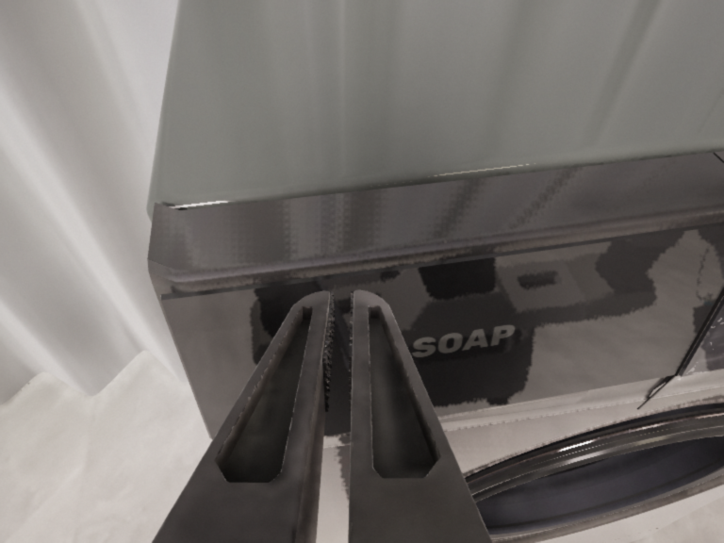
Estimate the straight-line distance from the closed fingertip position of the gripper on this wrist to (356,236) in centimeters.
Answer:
4.9

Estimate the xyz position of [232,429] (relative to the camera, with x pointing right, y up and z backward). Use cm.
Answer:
(-1.8, -2.2, -6.6)

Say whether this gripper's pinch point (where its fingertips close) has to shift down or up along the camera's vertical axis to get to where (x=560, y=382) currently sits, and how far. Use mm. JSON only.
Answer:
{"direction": "down", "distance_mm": 38}

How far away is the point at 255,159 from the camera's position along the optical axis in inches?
7.30

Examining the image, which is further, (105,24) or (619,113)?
(105,24)

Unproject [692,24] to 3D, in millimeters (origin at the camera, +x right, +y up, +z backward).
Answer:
(185, 139, -270)

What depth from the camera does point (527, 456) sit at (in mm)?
353

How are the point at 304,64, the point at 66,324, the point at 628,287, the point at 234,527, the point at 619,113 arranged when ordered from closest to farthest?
the point at 234,527 → the point at 628,287 → the point at 619,113 → the point at 304,64 → the point at 66,324

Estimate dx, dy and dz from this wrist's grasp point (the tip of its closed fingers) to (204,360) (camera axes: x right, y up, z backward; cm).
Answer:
(-4.9, -2.0, -5.1)

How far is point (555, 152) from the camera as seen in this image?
0.624 feet

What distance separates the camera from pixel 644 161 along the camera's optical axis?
0.185 meters

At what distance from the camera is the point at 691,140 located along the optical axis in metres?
0.197

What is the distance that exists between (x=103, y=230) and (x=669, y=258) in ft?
2.366

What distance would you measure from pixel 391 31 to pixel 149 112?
554 millimetres

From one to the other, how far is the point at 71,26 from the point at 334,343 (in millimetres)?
599

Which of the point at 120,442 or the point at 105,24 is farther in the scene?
the point at 120,442

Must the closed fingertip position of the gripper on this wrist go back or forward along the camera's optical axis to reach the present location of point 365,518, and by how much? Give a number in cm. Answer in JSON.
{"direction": "back", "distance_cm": 6.0}

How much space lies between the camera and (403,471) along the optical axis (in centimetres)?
6.3

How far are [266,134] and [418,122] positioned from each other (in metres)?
0.064

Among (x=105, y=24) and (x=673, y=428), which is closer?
(x=673, y=428)

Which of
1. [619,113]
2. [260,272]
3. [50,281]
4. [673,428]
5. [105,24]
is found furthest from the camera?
[50,281]

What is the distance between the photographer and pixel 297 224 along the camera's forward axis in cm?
15.9

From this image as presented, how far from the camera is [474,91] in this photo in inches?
8.66

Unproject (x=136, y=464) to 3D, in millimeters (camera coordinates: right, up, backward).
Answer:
(-439, -375, -937)

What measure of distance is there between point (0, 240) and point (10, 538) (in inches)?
21.28

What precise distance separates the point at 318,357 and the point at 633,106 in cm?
20.2

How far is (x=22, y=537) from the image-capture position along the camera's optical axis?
0.853m
